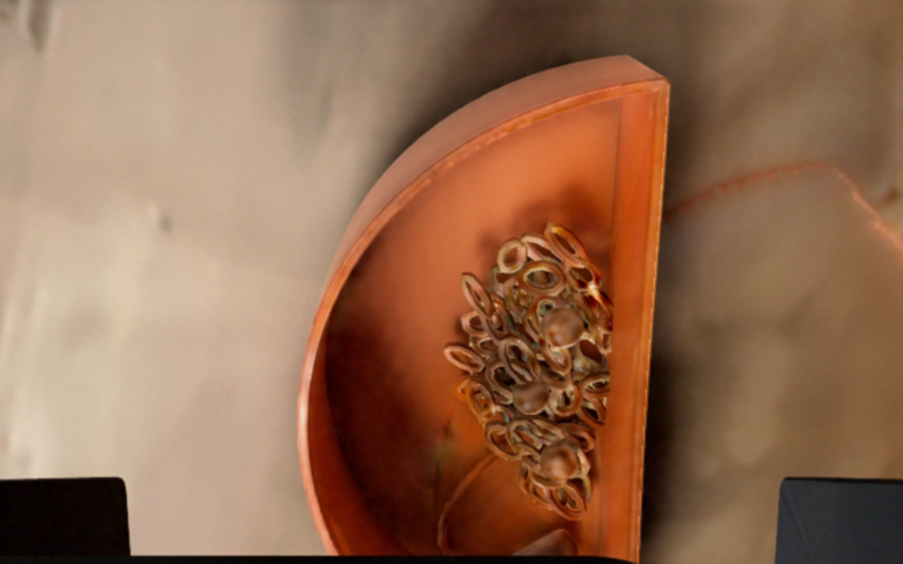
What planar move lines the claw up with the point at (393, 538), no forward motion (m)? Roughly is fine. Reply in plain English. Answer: It needs 0.01 meters left and 0.02 meters down.
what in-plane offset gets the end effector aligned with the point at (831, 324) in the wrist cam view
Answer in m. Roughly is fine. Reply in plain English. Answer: Just 0.06 meters right and 0.01 meters up.
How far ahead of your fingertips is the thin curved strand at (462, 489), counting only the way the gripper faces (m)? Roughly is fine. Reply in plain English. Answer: Looks like 0.04 meters.
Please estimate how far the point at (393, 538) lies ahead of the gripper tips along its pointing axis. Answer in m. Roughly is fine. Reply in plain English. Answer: 0.05 meters in the pointing direction.
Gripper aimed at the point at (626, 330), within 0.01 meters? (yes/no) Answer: No.
